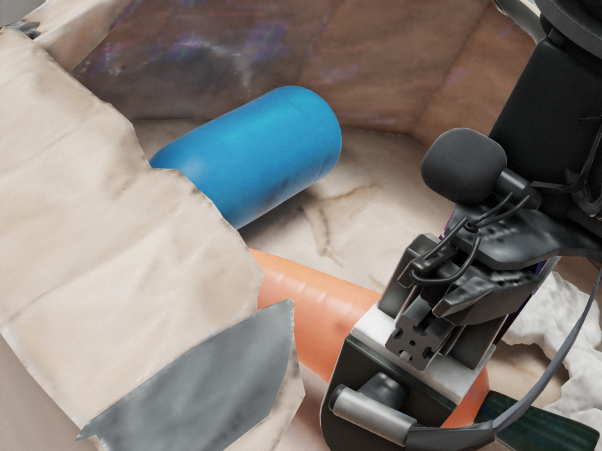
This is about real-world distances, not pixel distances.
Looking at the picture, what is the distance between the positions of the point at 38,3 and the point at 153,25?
0.036 m

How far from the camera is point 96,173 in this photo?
27.6 centimetres

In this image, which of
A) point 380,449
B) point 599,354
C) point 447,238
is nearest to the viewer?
point 447,238

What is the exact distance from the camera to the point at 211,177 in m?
0.379

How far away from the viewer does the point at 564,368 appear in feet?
1.398

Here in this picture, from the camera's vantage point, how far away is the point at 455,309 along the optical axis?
263 millimetres

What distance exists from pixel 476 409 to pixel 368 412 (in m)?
0.062

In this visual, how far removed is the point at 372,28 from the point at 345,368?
0.600 ft

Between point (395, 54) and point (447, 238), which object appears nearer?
point (447, 238)

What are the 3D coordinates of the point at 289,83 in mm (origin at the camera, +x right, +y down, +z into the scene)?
(-4, -49, 458)

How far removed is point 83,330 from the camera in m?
0.254

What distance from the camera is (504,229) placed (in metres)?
0.282

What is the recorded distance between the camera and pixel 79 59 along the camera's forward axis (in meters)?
0.316

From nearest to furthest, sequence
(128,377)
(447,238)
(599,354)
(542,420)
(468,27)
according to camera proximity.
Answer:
(128,377) < (447,238) < (542,420) < (599,354) < (468,27)

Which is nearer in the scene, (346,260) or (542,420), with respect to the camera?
(542,420)

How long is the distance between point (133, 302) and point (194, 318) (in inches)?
0.52

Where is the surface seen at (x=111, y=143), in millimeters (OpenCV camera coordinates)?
(-40, -18, 280)

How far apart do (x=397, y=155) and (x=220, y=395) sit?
0.839 ft

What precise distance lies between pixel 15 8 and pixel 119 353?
179 mm

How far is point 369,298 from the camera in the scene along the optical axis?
34.1 cm

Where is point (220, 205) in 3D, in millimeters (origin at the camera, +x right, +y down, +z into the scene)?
(-23, -6, 381)

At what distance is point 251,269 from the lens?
25.7 cm

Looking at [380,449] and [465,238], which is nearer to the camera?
[465,238]
